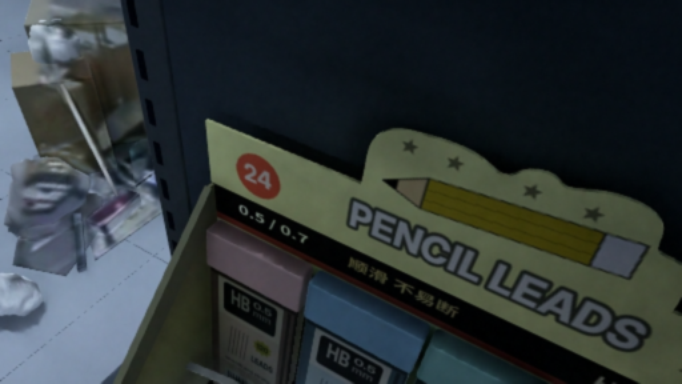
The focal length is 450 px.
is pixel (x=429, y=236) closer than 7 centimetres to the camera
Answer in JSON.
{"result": false}
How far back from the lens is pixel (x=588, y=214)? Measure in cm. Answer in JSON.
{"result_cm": 12.0}
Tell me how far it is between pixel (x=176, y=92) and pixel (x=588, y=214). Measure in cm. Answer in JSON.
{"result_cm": 17.9}
